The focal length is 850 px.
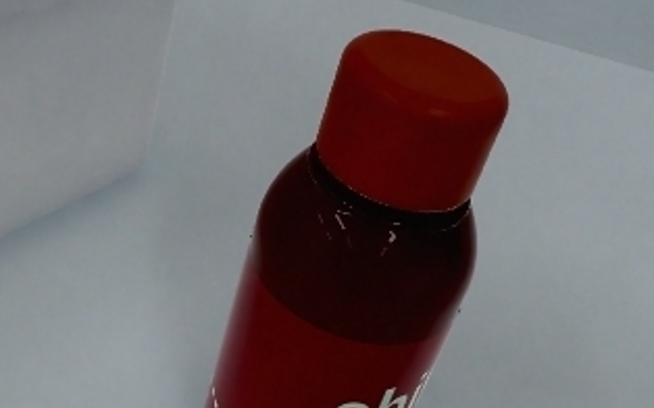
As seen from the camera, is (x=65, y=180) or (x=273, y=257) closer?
(x=273, y=257)

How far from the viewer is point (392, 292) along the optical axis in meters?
0.15

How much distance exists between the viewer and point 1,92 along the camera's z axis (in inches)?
7.70

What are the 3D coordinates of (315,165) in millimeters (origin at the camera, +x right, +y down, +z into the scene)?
(-2, -7, 152)

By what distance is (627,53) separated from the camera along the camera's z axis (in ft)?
1.58

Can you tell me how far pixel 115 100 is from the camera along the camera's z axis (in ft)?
0.77

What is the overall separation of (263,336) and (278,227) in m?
0.02

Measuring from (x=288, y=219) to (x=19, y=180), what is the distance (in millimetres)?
98

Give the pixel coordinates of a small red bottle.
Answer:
(321, 363)

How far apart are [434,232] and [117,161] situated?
0.428 ft

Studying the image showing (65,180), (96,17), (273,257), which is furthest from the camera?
(65,180)

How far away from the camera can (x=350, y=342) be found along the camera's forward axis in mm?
152

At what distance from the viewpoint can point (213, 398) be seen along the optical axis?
18.3 cm

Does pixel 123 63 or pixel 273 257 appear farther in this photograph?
pixel 123 63

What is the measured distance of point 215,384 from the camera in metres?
0.18

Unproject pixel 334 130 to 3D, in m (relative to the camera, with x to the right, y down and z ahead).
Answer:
(0.001, -0.013, 0.144)

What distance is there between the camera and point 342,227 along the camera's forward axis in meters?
0.15
